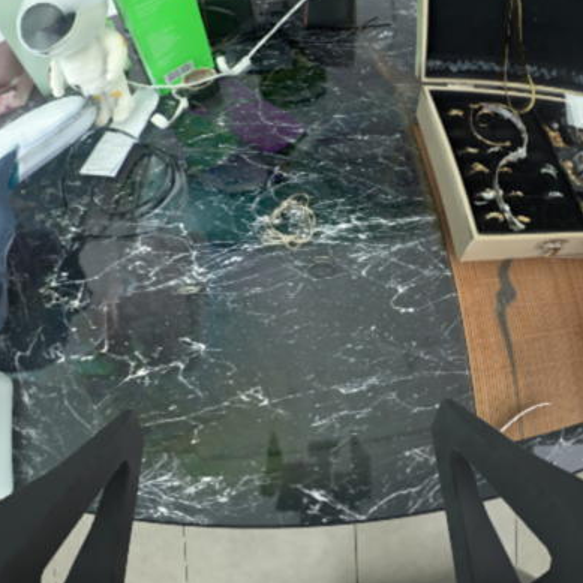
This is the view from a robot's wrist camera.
Q: How far away from the viewer does the spot at (363,463) sit?
A: Approx. 10.1 in.
Q: How much deeper does the spot at (432,147) sit in the image than the spot at (564,237)?
A: Approx. 2.8 in.
Q: Which lies at a shorter distance from the camera: the green carton at (182,36) or the brown mat at (513,354)?
A: The brown mat.
Q: What's the z-distance of the spot at (507,245) from the camera?
A: Approx. 10.8 in.
Q: Measure how far the jewelry box lid at (565,5) and the green carton at (182,36) are from each other.
A: Approx. 16.8 in.
Q: Please tell me the depth of the jewelry box lid at (565,5) as seen from the camera.
A: Approx. 9.8 in.
